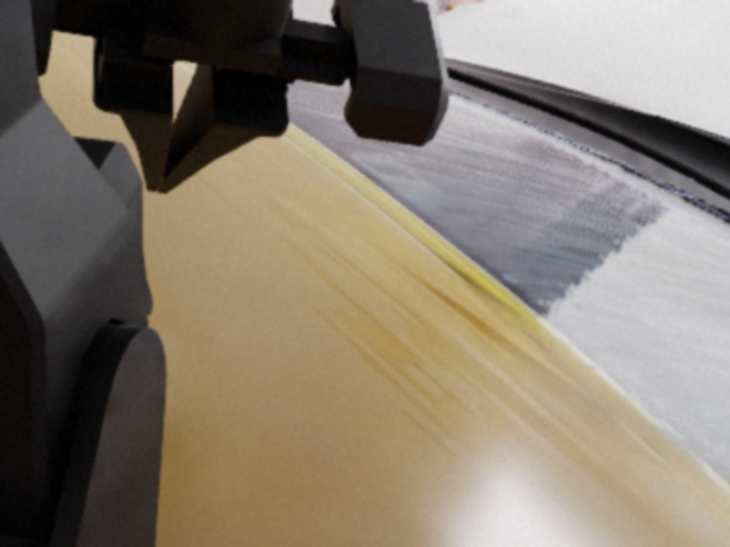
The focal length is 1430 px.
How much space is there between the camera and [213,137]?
21.25 inches

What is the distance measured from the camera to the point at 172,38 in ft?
1.631

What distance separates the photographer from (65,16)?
515mm

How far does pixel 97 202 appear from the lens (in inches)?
11.11

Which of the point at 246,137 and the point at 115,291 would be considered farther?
the point at 246,137

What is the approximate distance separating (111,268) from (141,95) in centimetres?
25.2

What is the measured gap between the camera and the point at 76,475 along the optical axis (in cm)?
26.9

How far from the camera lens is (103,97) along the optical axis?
0.518 m

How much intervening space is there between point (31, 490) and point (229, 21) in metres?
0.261

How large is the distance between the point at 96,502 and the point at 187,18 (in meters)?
0.257

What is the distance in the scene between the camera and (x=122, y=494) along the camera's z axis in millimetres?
287

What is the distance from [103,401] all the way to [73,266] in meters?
0.026

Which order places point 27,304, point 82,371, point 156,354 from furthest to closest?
point 156,354 > point 82,371 > point 27,304

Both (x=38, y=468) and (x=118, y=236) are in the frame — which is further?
(x=118, y=236)

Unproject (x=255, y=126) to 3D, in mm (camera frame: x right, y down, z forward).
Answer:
(-41, -55, 534)

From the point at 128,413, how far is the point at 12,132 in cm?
6.0

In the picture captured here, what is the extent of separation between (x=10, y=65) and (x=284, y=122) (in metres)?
0.280

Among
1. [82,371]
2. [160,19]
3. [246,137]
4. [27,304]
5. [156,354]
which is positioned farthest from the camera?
[246,137]

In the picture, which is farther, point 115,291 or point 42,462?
point 115,291

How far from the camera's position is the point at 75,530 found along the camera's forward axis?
0.266m

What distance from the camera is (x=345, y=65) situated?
21.52 inches

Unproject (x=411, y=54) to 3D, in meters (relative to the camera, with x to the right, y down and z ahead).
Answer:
(0.018, -0.083, 0.538)

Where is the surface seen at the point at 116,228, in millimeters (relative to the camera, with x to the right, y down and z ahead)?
(-49, -9, 285)
